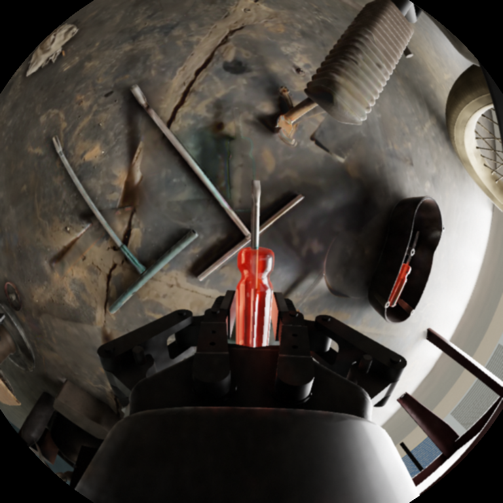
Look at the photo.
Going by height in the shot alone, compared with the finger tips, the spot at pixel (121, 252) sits higher.
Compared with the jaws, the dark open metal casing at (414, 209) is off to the right.
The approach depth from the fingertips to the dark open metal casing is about 12.7 centimetres.
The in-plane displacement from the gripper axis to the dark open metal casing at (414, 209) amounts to 26.2 centimetres to the right and 9.2 centimetres up.
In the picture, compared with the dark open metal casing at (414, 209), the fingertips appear lower.
